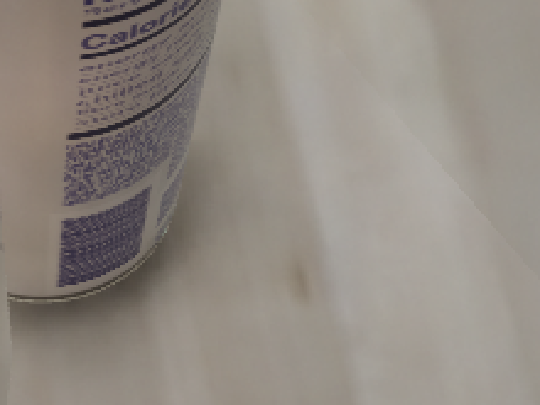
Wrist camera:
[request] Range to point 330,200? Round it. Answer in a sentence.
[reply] The camera is 34cm from point 330,200.
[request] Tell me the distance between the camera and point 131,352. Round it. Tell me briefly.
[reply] 32cm from the camera.
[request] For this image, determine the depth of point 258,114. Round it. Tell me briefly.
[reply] Estimated at 34cm.
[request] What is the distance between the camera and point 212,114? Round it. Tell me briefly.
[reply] Maybe 34cm.
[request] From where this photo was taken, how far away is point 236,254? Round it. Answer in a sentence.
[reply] I'd say 33cm.
